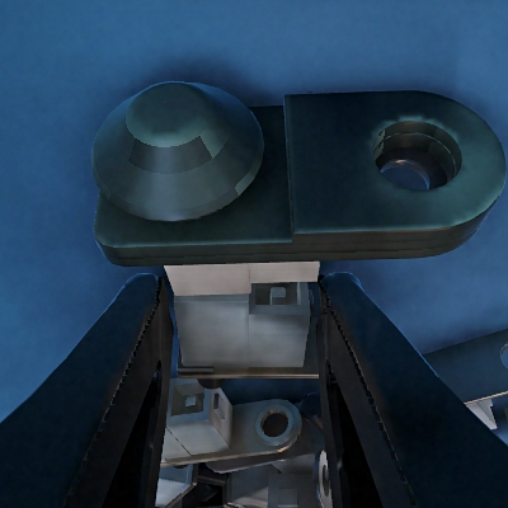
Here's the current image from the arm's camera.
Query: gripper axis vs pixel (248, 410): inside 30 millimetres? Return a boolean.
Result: false
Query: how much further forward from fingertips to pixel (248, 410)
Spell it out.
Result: eight millimetres
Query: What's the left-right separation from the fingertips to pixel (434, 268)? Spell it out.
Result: right by thirty-three millimetres
